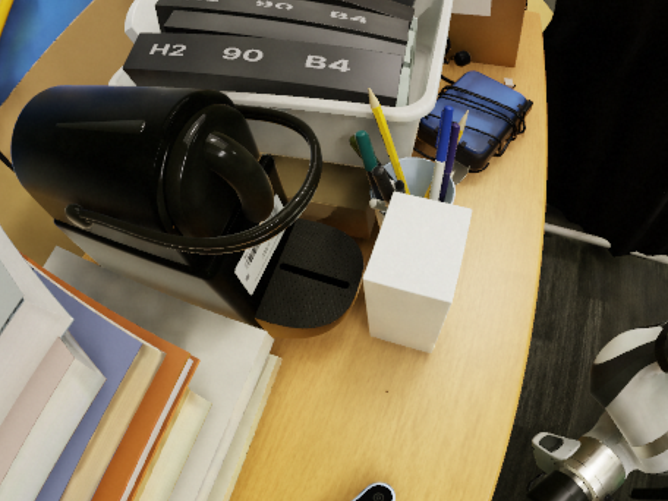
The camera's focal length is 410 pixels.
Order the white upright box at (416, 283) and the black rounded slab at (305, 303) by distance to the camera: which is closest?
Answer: The white upright box
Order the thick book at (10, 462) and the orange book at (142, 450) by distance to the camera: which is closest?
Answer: The thick book
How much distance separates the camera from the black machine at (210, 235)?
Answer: 246 mm
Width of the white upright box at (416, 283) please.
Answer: 57 mm
